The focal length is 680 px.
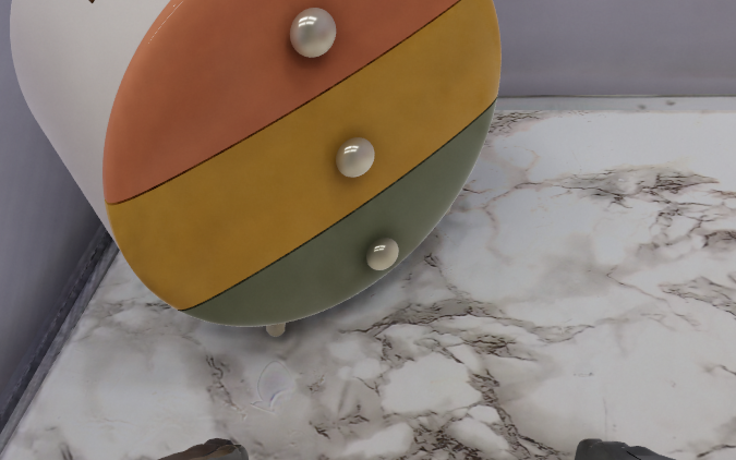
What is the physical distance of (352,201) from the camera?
0.380 metres

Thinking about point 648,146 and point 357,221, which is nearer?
point 357,221

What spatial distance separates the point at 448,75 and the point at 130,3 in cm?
16.8

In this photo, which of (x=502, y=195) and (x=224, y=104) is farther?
(x=502, y=195)

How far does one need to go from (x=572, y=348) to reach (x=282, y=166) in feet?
0.681

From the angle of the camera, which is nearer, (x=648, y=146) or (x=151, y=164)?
(x=151, y=164)

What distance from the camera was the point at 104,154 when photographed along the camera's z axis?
296 mm

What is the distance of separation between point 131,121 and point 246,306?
0.448 feet

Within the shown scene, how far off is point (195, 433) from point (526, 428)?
20.1 cm

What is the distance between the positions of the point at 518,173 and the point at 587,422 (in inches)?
7.81

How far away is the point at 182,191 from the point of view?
315 millimetres

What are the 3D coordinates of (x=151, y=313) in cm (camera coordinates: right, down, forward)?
(-15.6, 6.0, 49.6)

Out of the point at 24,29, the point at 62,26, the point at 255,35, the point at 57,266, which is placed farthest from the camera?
the point at 57,266

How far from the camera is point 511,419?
1.276ft

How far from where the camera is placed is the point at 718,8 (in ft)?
1.615

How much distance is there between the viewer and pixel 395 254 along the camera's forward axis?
16.25 inches

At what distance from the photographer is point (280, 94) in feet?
1.027

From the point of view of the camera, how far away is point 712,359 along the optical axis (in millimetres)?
386

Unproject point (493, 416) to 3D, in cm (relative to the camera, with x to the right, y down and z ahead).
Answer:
(7.2, 10.8, 39.2)

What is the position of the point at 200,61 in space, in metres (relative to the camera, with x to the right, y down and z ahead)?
(-0.070, -0.070, 0.285)

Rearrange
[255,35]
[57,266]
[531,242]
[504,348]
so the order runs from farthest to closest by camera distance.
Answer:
[57,266], [531,242], [504,348], [255,35]

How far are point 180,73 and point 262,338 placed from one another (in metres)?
0.225

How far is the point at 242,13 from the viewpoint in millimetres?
285
